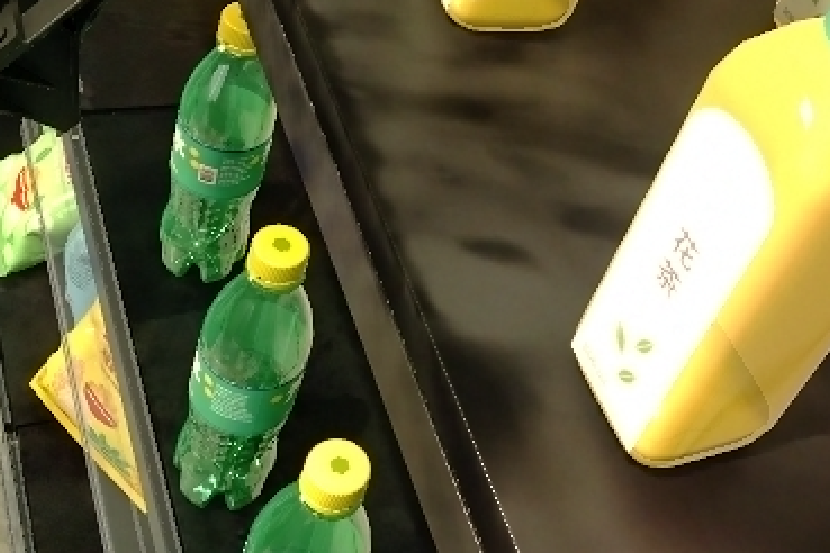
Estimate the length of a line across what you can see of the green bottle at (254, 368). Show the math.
Actual size ≈ 6.2 cm
Edges: (195, 351), (301, 383)
Apparent size = √((301 − 195)² + (383 − 351)²) = 111 px
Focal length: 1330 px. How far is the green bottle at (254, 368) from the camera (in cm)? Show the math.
Depth = focal length × actual size / apparent size = 1330 × 6.2 / 111 = 74.3 cm
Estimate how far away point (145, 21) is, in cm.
111.6
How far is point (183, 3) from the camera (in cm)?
114.6
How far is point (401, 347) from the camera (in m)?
0.425
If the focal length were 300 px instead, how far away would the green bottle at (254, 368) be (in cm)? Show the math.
Depth = focal length × actual size / apparent size = 300 × 6.2 / 111 = 16.8 cm
